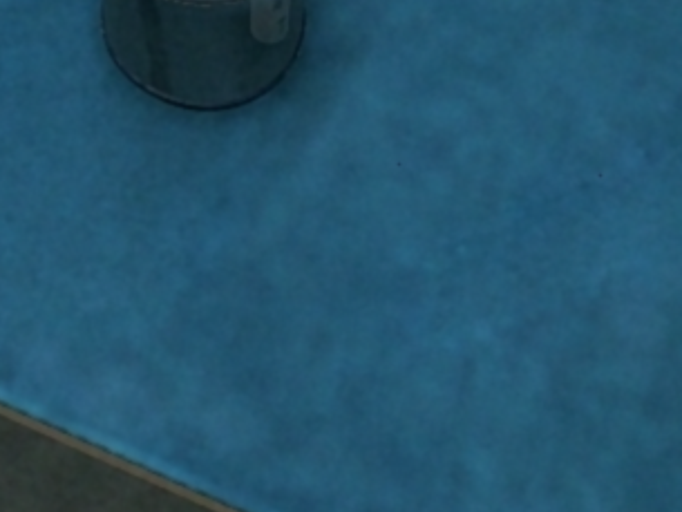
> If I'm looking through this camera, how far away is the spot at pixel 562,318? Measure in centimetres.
109.4 cm
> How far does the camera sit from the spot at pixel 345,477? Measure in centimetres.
106.4 cm
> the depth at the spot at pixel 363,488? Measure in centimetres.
106.2 cm
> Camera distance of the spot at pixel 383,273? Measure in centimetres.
109.8 cm
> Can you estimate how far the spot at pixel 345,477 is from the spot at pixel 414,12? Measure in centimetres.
20.5 cm
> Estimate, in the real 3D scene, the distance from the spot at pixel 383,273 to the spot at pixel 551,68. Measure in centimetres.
11.6 cm
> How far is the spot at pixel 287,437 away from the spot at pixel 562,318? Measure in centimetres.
12.0 cm
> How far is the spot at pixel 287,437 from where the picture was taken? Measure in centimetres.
106.9 cm
